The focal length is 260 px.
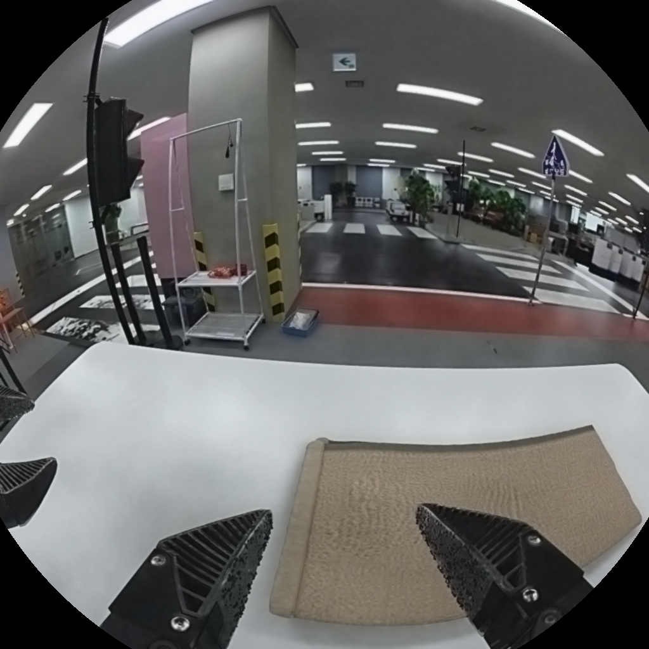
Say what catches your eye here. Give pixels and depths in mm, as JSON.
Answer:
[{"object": "rack", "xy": [225, 328], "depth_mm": 1899}, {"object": "post", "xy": [149, 281], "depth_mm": 1547}]

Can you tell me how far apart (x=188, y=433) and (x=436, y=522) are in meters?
0.28

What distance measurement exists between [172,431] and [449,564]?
0.998 ft

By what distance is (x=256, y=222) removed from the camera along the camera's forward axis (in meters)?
1.76

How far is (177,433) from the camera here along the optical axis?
25.4 cm

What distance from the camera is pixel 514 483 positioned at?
169 mm

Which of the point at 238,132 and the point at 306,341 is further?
the point at 306,341

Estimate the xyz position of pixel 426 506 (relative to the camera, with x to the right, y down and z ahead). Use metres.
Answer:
(0.043, 0.077, 0.086)

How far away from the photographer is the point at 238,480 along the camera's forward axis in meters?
0.21

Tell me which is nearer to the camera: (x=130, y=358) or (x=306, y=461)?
(x=306, y=461)

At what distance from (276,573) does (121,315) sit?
187.4cm

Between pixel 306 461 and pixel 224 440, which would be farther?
pixel 224 440

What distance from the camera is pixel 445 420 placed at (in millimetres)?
272

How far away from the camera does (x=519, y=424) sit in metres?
0.25

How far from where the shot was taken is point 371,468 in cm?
20.6

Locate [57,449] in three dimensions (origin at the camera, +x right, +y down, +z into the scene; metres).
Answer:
(-0.362, 0.170, 0.187)

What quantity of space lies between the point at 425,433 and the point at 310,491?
147mm

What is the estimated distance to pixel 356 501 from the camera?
0.18m
